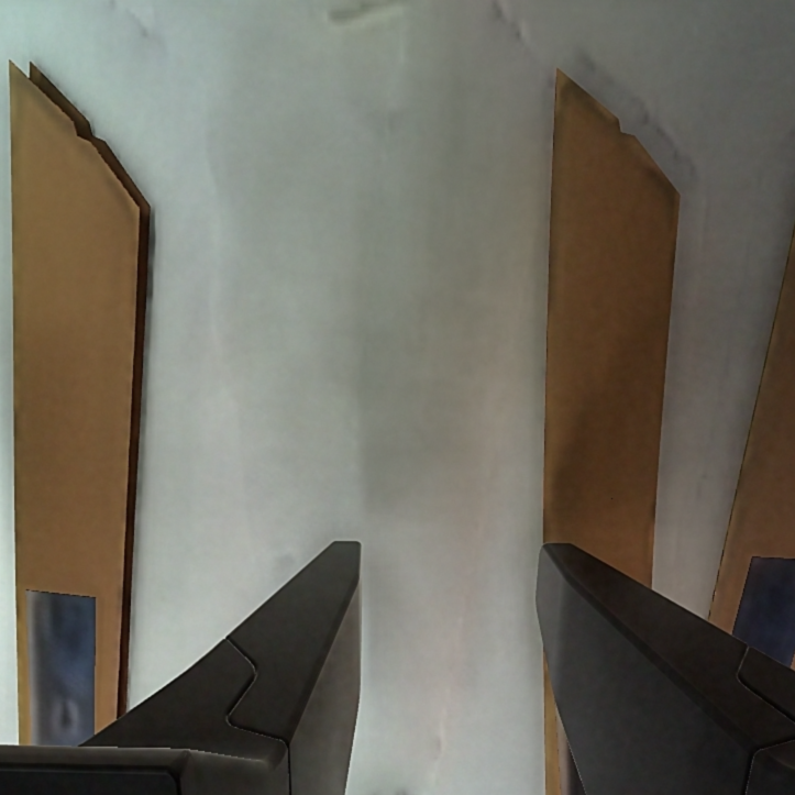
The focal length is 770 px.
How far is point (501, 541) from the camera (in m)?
0.123
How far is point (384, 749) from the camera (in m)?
0.137
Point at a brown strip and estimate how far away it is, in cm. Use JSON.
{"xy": [595, 365], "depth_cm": 11.1}
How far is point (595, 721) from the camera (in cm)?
8.6
